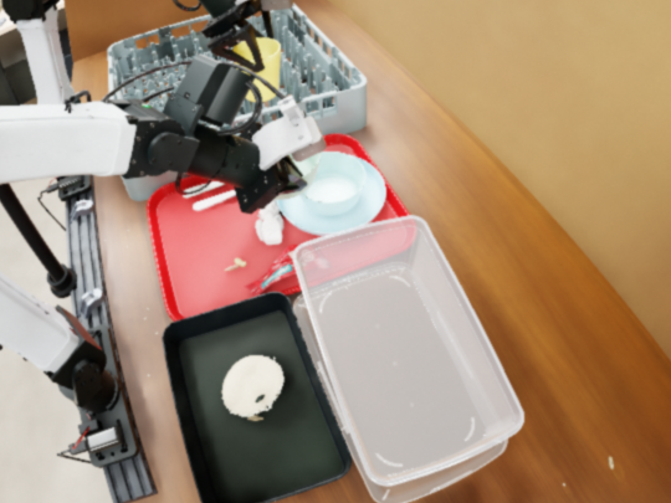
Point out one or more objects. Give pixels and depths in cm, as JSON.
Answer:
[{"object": "clear plastic bin", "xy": [409, 312], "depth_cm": 62.7}, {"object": "white rice", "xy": [257, 368], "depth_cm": 57.6}, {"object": "crumpled white napkin", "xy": [269, 225], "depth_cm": 70.0}, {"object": "black bin", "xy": [237, 460], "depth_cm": 51.7}, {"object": "red snack wrapper", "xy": [283, 263], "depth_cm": 67.1}]

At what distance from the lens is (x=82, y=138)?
1.056ft

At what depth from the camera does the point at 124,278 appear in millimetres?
680

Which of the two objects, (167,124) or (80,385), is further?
(80,385)

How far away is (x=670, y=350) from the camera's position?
0.560 m

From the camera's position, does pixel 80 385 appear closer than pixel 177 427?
Yes

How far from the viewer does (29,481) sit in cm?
112.1

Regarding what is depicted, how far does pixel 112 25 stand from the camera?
1.092 metres

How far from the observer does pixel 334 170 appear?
0.782m

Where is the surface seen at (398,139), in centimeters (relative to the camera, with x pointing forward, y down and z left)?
(86.0, -22.0, -12.3)

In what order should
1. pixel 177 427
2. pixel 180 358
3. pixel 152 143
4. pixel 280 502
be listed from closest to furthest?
pixel 152 143, pixel 280 502, pixel 177 427, pixel 180 358

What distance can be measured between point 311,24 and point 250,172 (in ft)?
2.071

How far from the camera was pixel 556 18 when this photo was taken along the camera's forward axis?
556mm

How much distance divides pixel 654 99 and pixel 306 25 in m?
0.799

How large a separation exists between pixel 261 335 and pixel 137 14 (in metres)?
1.056

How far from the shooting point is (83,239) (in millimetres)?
704

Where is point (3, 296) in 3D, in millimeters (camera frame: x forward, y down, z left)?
(322, 43, 294)

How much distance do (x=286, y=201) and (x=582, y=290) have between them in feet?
1.693
